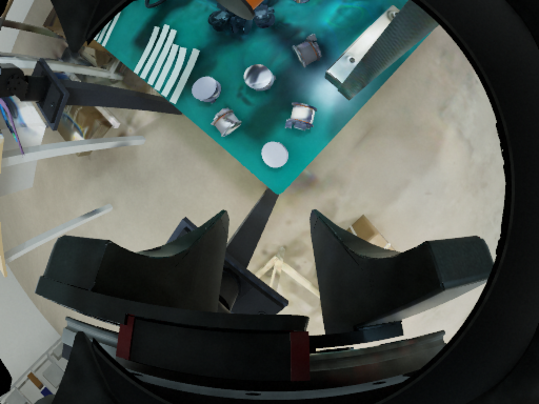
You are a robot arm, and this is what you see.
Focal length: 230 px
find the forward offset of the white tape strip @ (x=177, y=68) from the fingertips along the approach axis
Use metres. 0.245 metres.
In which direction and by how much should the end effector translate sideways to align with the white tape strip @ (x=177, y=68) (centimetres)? Left: 13.9 centimetres.
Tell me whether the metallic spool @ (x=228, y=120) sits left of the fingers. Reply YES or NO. YES.
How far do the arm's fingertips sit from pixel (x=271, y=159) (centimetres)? 15.0 centimetres.
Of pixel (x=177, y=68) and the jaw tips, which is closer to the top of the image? Pixel (x=177, y=68).
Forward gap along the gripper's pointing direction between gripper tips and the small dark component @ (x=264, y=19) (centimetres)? 25.1 centimetres.
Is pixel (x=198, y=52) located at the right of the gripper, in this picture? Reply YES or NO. NO.
